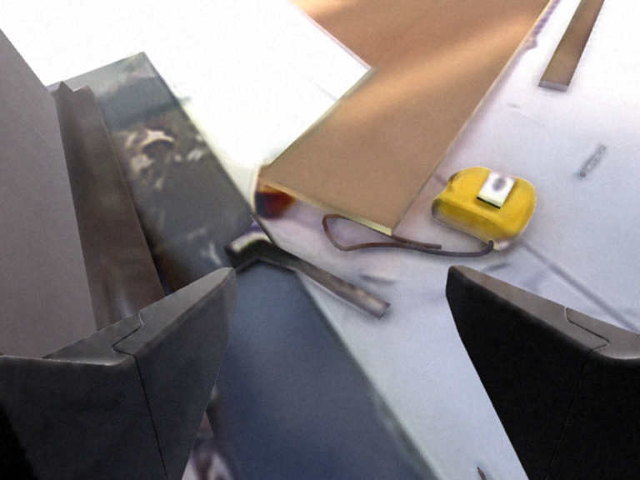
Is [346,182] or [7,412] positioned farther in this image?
[346,182]

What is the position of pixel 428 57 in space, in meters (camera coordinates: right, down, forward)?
(0.127, -0.214, 0.424)

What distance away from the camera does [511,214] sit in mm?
281

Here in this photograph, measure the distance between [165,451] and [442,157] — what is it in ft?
0.991

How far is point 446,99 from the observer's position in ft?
1.197

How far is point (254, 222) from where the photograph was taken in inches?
13.23

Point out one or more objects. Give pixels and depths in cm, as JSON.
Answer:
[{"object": "narrow brown strip", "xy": [567, 62], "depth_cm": 42.6}, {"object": "spanner", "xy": [271, 252], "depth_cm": 31.1}, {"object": "yellow tape measure", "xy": [466, 202], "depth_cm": 29.4}, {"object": "long flat brown board", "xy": [330, 159], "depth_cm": 32.7}]

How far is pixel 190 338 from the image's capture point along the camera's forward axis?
77mm

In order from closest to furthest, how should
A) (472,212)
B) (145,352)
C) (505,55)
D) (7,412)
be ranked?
(7,412) → (145,352) → (472,212) → (505,55)

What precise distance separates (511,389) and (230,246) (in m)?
0.272

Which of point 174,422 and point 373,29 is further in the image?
point 373,29

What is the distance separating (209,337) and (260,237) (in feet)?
0.784

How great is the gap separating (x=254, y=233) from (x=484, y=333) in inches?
10.24

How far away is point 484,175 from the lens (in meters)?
0.310

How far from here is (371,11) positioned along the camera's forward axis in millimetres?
587

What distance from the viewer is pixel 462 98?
0.362m

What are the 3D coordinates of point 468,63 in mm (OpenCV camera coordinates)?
(166, -197, 403)

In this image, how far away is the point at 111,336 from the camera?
0.214 ft
